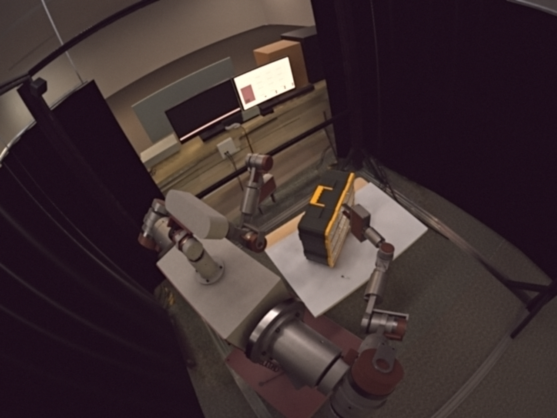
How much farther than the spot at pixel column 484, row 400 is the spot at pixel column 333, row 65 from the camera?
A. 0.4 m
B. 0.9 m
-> B
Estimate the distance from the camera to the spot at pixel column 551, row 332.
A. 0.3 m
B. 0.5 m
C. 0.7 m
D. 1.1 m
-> D
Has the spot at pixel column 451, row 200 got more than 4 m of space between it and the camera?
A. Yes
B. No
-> B
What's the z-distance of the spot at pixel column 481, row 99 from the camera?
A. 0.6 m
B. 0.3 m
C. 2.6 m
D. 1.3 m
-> D
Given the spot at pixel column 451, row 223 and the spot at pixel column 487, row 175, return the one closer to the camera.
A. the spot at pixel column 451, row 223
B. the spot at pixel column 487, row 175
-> B
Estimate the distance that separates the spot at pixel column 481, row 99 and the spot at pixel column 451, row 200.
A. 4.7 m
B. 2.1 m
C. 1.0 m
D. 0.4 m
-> C
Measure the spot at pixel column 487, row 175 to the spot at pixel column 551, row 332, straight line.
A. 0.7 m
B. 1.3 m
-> B
